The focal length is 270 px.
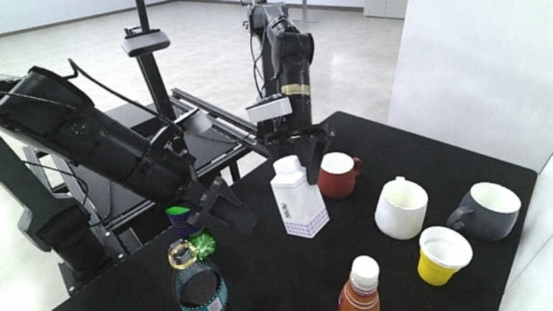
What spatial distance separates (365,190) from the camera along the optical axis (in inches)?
27.07

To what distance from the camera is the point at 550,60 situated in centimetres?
57.9

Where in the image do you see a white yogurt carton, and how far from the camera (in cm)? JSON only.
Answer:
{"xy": [299, 211], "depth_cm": 42.3}

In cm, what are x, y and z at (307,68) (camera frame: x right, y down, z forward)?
(5.1, -14.4, 45.0)

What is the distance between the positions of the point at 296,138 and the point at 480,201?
44.8cm

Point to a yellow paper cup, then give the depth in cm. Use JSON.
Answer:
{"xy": [426, 263], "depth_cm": 46.3}

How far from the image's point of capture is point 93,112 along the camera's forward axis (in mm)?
264

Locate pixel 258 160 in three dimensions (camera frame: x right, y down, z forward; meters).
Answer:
(-0.134, 0.041, 2.054)

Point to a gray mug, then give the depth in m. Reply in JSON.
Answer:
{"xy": [492, 211], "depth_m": 0.499}

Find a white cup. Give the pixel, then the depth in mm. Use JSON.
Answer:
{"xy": [401, 198], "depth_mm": 609}

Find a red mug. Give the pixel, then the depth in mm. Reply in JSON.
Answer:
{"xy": [339, 173], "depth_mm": 618}

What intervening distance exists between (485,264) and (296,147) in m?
0.537

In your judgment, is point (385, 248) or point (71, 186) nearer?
point (385, 248)

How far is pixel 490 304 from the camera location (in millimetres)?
454

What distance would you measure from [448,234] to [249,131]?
2.550 feet

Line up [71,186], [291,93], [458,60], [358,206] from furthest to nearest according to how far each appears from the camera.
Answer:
[71,186] → [458,60] → [358,206] → [291,93]

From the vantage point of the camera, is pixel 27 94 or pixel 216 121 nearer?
pixel 27 94

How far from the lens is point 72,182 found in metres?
0.914

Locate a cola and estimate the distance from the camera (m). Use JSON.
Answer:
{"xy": [192, 274], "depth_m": 0.324}

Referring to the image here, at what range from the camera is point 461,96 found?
2.414 ft

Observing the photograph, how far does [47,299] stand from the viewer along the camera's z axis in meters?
1.332

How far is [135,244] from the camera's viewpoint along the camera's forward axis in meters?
1.239

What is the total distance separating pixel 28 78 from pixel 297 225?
0.371m
